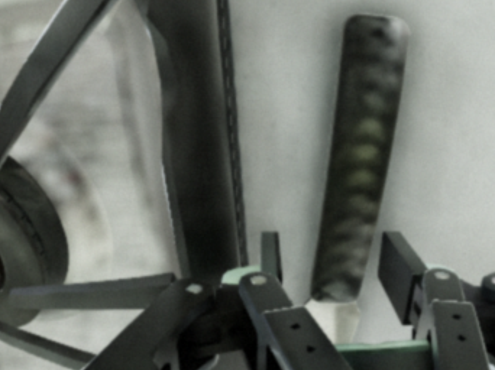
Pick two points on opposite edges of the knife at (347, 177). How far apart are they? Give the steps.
Actual size ~ 2.4 cm
Edges: (324, 174), (386, 183)
Size in pixels = sqrt((386 - 324)**2 + (183 - 174)**2) = 63 px
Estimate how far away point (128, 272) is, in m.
0.231
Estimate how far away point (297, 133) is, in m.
0.165
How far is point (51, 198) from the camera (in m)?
0.200
